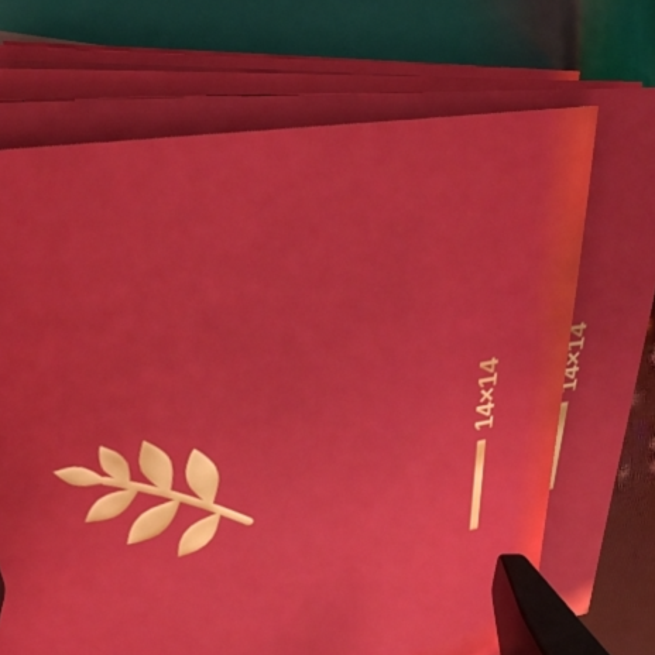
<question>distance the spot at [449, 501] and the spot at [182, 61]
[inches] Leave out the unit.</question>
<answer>4.5</answer>
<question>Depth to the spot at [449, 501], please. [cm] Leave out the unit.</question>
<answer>17.0</answer>
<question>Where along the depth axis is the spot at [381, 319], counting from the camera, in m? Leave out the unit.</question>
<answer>0.146</answer>
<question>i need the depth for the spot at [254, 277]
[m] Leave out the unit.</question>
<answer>0.135</answer>
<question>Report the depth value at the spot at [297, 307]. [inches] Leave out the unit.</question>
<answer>5.5</answer>
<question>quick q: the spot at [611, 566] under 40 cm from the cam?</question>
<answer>yes</answer>
